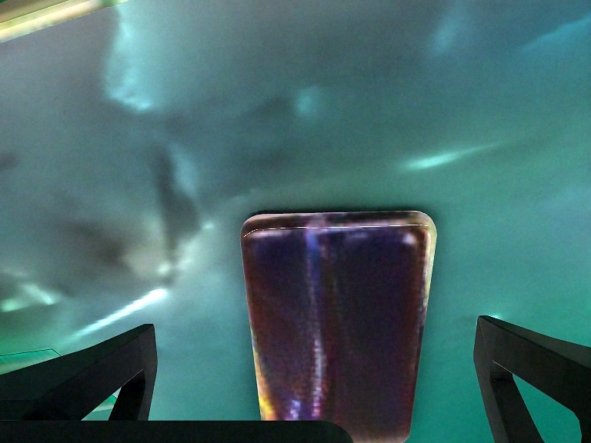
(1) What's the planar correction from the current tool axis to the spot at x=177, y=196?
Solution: 0.05 meters left / 0.02 meters up
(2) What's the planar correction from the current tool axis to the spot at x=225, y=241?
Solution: 0.03 meters left / 0.00 meters up
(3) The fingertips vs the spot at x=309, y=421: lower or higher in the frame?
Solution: higher
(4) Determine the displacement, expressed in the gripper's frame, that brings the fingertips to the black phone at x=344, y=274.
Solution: 0.01 meters right / 0.01 meters down / 0.06 meters forward
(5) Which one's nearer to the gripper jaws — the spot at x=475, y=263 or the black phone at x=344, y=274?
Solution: the black phone
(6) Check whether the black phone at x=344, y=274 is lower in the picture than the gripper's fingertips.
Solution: no
